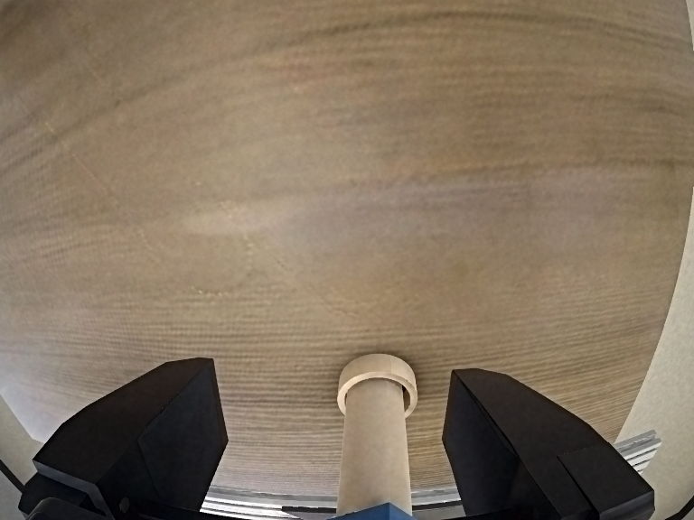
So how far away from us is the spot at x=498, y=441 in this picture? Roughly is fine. about 2 inches
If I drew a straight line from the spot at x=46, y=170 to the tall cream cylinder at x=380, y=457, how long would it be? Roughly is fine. about 9 inches
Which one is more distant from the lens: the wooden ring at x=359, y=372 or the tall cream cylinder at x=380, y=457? the wooden ring
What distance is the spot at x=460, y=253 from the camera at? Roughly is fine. about 6 inches
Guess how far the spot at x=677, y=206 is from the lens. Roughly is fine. about 6 inches
